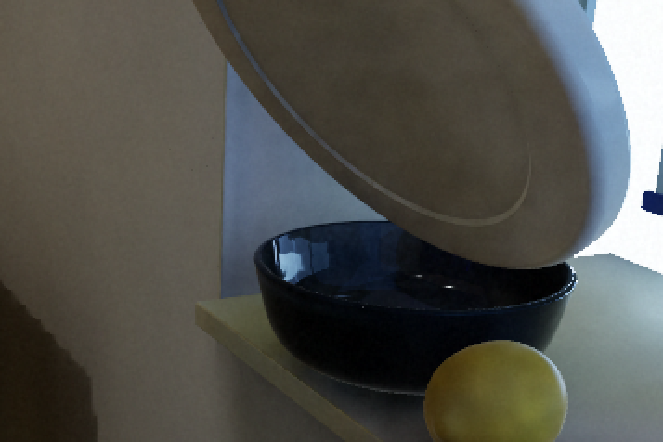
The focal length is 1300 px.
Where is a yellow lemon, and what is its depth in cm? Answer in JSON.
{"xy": [470, 418], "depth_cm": 62.1}
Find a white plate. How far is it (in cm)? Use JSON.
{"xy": [433, 4], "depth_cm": 50.9}
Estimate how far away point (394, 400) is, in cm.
74.0
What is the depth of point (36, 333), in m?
1.34
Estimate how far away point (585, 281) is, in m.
0.98
